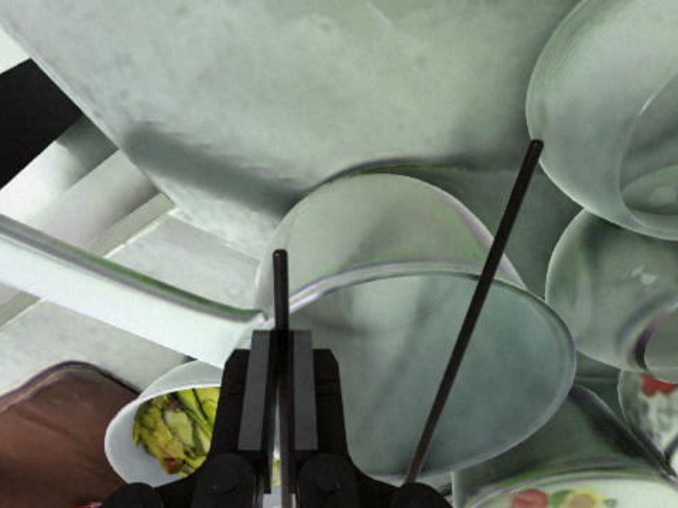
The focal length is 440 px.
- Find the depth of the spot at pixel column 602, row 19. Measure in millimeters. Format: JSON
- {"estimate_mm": 176}
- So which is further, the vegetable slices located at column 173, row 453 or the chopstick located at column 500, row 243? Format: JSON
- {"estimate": "vegetable slices"}
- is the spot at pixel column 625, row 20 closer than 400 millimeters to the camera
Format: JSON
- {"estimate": true}
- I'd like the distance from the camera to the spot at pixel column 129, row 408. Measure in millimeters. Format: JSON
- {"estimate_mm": 265}
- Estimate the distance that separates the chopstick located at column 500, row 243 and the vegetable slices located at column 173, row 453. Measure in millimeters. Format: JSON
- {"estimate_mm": 266}
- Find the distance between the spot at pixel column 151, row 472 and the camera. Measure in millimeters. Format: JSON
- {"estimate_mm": 333}
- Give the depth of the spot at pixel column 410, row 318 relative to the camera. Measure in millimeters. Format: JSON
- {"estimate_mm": 318}
